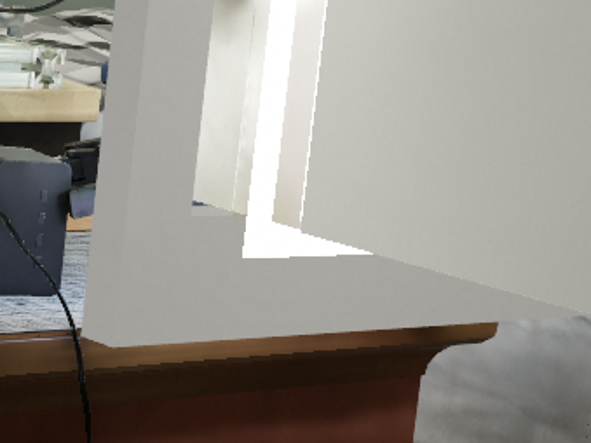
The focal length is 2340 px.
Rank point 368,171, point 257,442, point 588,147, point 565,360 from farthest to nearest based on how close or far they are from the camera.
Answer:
point 565,360
point 257,442
point 368,171
point 588,147

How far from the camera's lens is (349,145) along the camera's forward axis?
1.40 m

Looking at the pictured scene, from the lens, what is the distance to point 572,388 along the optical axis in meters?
2.12

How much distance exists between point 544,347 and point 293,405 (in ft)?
1.32

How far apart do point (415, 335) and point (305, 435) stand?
0.12 meters

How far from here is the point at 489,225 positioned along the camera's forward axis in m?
1.31

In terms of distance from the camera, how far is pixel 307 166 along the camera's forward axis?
1422 mm

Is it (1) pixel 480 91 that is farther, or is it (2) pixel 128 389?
(2) pixel 128 389

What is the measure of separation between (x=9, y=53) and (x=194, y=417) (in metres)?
0.55

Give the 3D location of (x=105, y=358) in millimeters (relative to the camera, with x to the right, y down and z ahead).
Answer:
(-131, 95, 1617)

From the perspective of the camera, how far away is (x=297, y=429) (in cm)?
181.8

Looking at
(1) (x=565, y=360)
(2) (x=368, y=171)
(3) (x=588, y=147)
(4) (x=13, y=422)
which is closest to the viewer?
(3) (x=588, y=147)

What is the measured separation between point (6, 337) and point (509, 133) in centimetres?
42.3

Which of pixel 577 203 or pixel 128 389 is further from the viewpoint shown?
pixel 128 389

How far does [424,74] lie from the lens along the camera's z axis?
1349 mm

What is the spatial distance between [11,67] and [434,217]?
912 mm

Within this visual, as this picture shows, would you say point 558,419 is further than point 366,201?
Yes

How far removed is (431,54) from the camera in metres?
1.34

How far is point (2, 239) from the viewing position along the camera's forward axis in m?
1.67

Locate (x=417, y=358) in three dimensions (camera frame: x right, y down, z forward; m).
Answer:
(0.098, 0.110, 1.890)

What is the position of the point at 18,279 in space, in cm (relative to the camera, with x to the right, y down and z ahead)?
(-20.0, 4.2, 168.4)

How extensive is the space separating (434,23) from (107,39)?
2128 mm

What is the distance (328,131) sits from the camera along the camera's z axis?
4.620 feet
